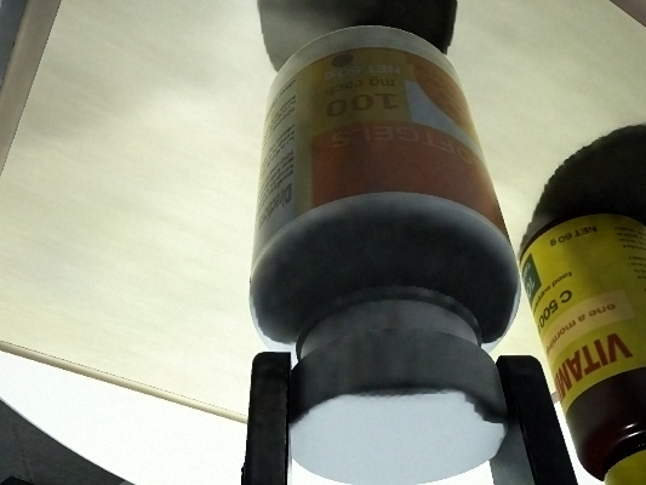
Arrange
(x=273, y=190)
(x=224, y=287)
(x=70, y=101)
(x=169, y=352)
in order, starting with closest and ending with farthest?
(x=273, y=190) < (x=70, y=101) < (x=224, y=287) < (x=169, y=352)

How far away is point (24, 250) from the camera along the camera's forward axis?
26.4 centimetres

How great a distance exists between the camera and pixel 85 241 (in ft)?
0.856

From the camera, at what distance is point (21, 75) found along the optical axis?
206 millimetres

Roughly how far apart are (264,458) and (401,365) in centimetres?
2.6

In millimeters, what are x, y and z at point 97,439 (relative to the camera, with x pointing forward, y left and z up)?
(486, 172, -150)

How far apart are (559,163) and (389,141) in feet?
0.419

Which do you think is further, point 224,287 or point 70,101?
point 224,287

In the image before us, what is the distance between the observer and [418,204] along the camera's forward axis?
0.118 meters

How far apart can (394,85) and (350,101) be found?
11mm

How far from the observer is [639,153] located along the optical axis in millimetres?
233

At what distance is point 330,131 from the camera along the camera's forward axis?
0.137 metres

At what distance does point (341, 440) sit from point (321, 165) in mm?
53

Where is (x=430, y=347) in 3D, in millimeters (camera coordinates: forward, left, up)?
(106, -18, -17)

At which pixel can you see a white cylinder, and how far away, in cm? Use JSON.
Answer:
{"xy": [423, 429], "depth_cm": 11.2}

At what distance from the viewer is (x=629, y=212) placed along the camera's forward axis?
253 mm

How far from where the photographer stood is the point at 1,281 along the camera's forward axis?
0.911 feet

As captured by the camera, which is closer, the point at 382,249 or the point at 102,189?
the point at 382,249
